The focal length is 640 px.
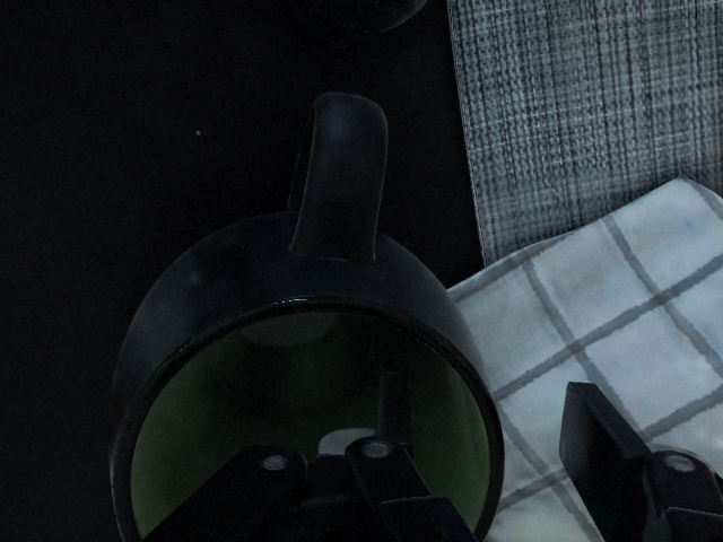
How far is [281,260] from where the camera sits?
0.485 feet

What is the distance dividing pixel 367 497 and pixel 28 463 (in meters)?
0.190

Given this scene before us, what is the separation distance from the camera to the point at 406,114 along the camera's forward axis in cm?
23.4

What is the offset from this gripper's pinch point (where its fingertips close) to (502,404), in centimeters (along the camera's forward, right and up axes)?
(7.1, 2.0, -1.3)

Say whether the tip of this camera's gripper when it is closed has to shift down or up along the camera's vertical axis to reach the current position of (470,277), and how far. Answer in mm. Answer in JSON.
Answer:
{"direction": "up", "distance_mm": 34}

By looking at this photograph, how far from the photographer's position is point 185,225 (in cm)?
23.1

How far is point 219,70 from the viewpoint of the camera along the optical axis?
0.221 m

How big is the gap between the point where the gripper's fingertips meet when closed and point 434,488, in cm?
4.0

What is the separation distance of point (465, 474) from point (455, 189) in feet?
0.365

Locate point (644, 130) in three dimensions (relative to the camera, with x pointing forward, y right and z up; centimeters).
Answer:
(24.9, 11.0, 5.5)

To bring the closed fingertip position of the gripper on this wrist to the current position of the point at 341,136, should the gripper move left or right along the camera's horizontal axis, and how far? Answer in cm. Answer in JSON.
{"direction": "left", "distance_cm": 3.6}

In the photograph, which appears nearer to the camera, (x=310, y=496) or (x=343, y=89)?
(x=310, y=496)

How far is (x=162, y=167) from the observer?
0.738 feet

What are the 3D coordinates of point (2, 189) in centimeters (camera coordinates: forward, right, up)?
(21.8, -12.2, 2.8)

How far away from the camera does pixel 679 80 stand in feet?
0.809

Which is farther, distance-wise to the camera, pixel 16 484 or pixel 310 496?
pixel 16 484

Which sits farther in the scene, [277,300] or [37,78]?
[37,78]

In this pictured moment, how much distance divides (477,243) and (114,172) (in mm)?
136

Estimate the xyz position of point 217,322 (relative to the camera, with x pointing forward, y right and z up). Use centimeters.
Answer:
(13.1, -2.9, -1.1)

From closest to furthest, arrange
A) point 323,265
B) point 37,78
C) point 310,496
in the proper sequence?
1. point 310,496
2. point 323,265
3. point 37,78

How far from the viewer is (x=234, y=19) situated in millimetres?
218

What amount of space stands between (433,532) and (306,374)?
155 millimetres

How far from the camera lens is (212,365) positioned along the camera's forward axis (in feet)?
0.778

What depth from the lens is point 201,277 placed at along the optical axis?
152 mm

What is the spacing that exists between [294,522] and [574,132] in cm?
18.9

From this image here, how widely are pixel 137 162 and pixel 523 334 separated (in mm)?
154

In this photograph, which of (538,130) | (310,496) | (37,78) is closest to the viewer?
(310,496)
